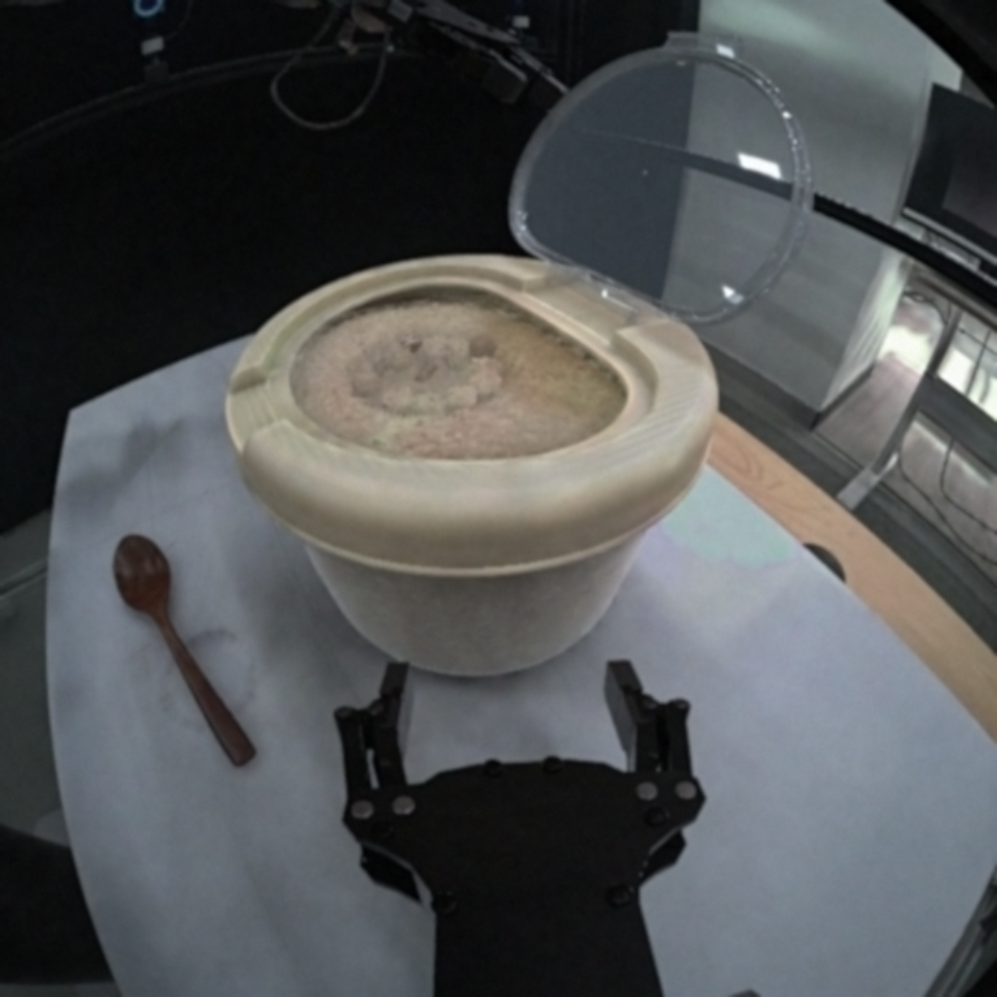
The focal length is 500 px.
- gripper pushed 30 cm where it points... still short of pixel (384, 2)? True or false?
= false
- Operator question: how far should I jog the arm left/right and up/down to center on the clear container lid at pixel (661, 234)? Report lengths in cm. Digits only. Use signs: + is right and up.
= [+7, +16]
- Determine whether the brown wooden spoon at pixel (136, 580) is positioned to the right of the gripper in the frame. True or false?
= false
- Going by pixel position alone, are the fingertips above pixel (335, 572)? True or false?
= false
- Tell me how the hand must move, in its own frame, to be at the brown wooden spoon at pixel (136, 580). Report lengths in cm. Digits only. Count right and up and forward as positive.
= [-24, -2, +10]
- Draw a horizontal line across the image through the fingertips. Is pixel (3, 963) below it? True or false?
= true
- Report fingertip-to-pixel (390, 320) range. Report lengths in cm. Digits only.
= 17
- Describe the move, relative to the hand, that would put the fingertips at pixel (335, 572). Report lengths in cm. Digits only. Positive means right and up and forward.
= [-7, +3, +2]
